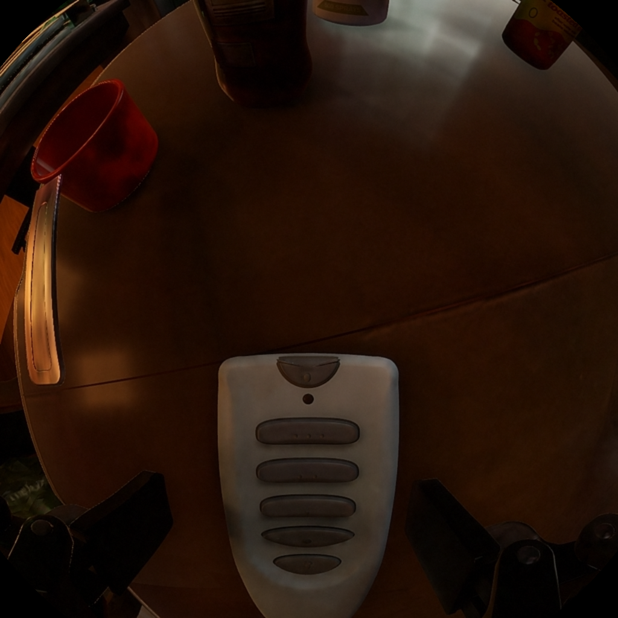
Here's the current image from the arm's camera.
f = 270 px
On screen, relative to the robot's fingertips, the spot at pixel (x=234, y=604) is lower.
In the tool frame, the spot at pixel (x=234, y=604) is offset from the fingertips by 3.0 centimetres to the left, 8.5 centimetres down and 0.7 centimetres forward.
